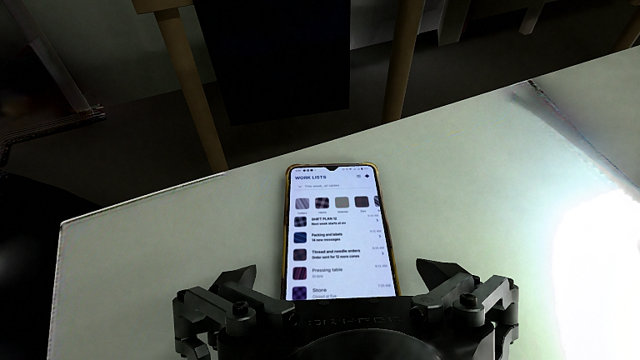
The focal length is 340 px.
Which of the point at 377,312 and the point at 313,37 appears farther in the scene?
the point at 313,37

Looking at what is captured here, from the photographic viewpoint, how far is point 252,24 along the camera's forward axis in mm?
774

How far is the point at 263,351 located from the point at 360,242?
0.466 ft

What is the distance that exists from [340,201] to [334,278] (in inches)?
2.50

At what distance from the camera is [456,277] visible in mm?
142

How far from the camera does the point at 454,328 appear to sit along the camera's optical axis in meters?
0.112

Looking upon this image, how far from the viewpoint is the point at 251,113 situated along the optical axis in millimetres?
922

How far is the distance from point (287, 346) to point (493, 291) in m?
0.078

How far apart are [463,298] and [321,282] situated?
0.387 feet

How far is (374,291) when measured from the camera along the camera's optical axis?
21.5 cm

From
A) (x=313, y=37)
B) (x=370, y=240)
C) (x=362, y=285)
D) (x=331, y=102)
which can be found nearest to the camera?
(x=362, y=285)

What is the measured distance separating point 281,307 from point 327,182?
16.4cm

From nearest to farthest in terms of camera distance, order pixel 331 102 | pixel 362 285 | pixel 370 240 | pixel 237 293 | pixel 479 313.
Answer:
pixel 479 313 → pixel 237 293 → pixel 362 285 → pixel 370 240 → pixel 331 102

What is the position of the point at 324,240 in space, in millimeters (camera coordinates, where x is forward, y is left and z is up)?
(240, -3, -42)

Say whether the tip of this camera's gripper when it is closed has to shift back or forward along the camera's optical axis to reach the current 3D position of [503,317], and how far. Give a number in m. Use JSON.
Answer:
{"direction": "back", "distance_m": 0.085}

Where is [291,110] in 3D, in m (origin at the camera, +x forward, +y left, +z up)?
(0.966, 0.081, 0.197)

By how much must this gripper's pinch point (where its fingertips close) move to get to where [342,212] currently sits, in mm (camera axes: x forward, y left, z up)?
(24, -6, 31)

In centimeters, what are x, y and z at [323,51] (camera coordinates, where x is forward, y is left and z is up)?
(87.5, -1.0, 32.9)

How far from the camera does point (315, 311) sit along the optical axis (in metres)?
0.128

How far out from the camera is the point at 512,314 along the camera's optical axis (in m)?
0.146

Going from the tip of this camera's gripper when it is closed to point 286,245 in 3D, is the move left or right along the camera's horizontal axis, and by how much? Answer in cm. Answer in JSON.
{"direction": "left", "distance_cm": 3.4}

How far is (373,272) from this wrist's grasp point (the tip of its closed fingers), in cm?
2.7

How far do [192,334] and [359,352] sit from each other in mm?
96

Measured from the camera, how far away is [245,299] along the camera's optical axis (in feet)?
0.425

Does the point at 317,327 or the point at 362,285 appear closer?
the point at 317,327

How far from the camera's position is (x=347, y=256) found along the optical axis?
9.10 inches

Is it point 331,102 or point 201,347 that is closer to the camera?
point 201,347
